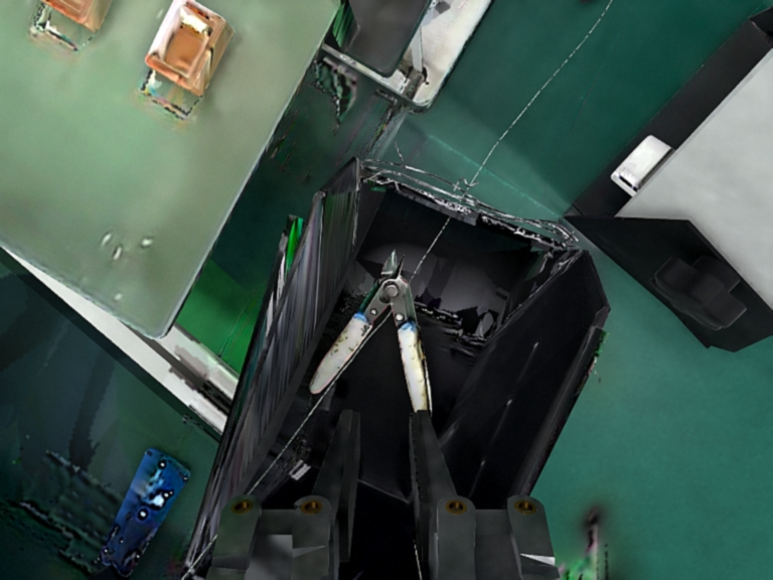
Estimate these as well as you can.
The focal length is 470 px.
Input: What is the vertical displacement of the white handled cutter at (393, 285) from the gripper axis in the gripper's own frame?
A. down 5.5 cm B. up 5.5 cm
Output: B.
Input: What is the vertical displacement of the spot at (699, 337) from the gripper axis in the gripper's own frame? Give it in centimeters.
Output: Up 1.7 cm
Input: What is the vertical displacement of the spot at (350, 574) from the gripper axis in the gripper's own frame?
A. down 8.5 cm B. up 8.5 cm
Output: A.
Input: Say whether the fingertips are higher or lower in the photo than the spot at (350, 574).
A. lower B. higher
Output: B.
